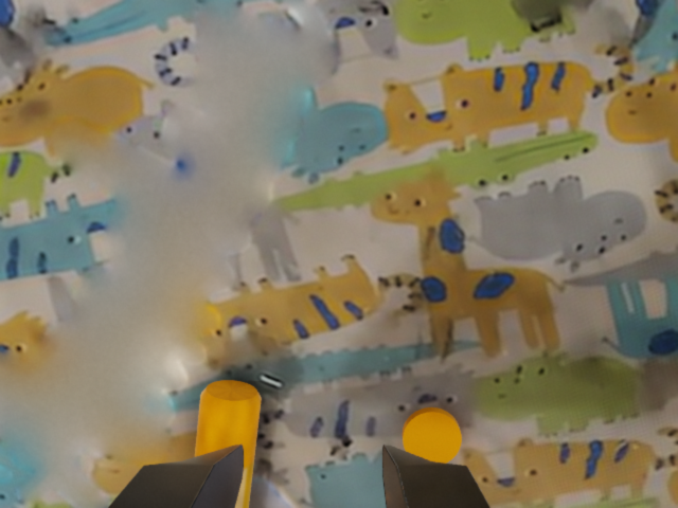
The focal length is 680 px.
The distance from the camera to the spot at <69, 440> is 7.9in.
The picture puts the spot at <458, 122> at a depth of 7.1in.
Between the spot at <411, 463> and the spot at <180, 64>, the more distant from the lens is the spot at <180, 64>.
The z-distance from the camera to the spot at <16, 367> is 7.8in.
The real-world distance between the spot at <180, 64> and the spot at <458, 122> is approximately 2.9in.
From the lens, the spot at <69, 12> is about 7.0in away.
